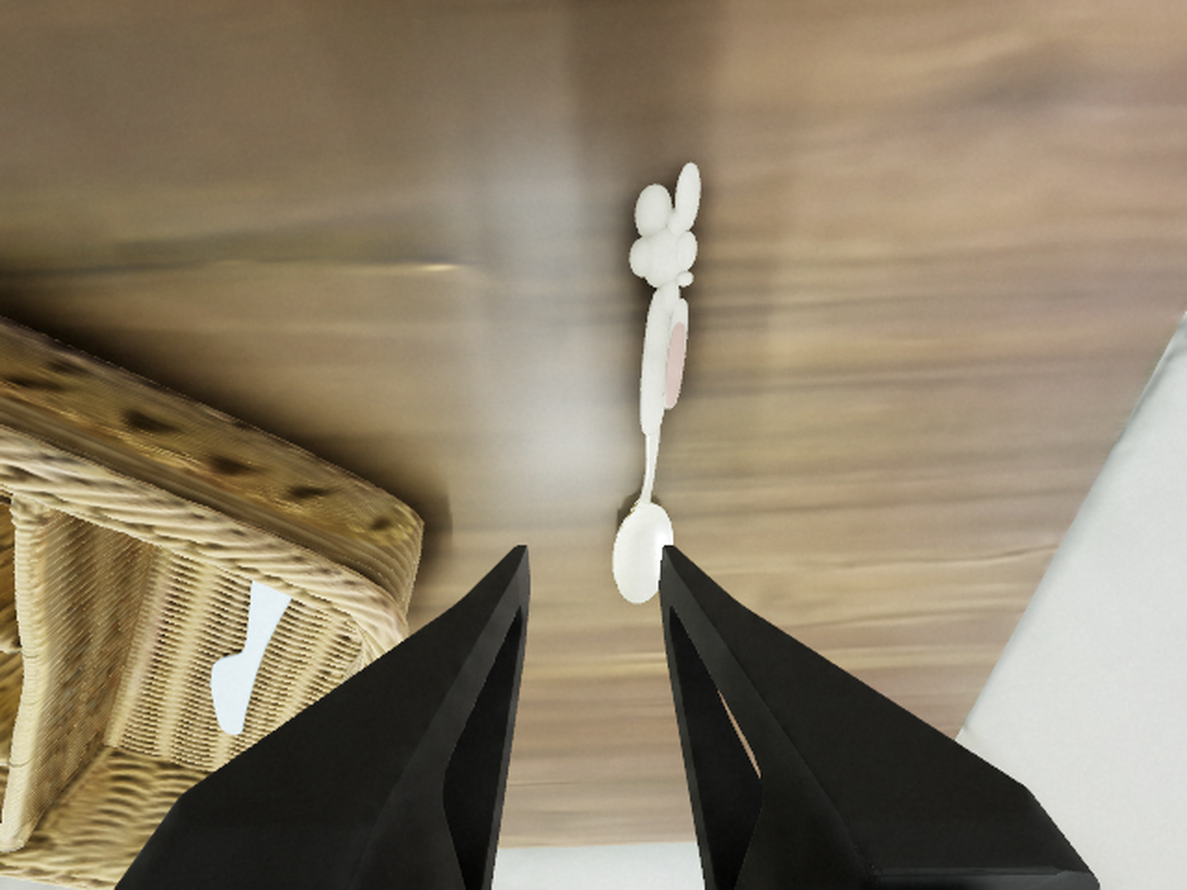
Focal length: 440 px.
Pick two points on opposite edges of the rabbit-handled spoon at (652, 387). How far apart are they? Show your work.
Real size ≈ 17.9 cm
Edges: (635, 602), (668, 193)
Size in the image = √((668 − 635)² + (602 − 193)²) = 410 px
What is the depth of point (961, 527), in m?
0.224
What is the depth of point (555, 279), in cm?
16.9
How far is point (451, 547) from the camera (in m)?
0.227
